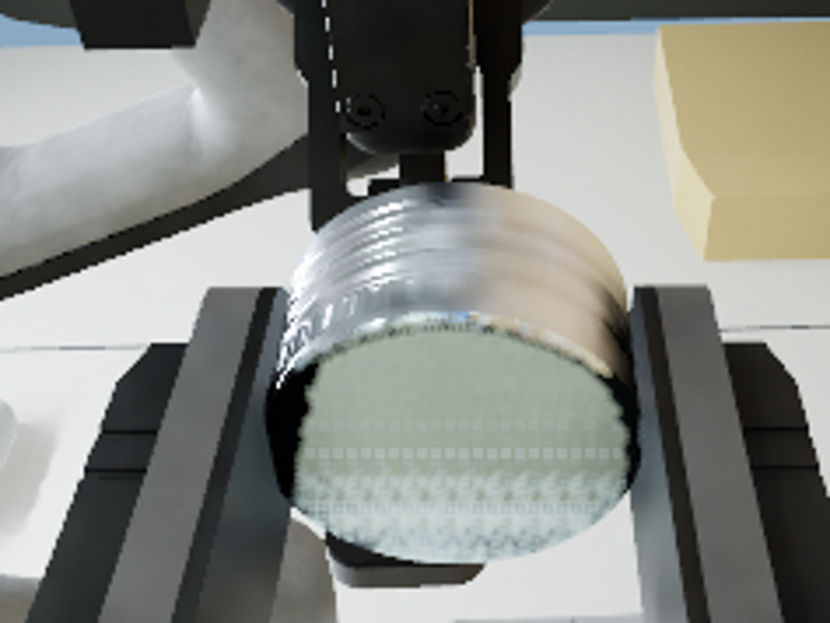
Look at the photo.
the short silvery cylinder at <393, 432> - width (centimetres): 3
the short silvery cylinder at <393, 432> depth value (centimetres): 10
